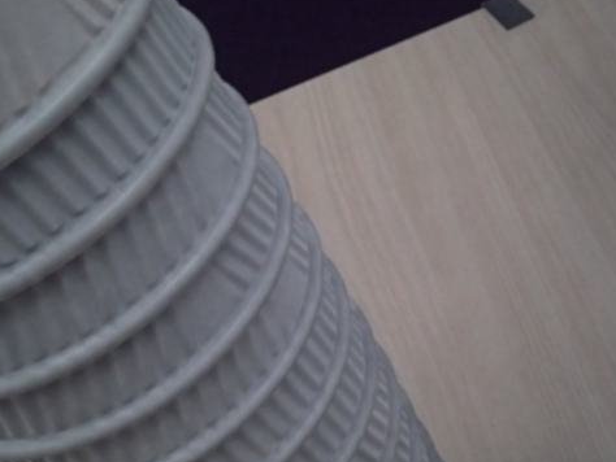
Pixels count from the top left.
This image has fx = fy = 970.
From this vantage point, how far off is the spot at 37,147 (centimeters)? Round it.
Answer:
13 centimeters.
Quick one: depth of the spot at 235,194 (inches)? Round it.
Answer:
6 inches.
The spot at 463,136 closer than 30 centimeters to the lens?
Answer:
No.
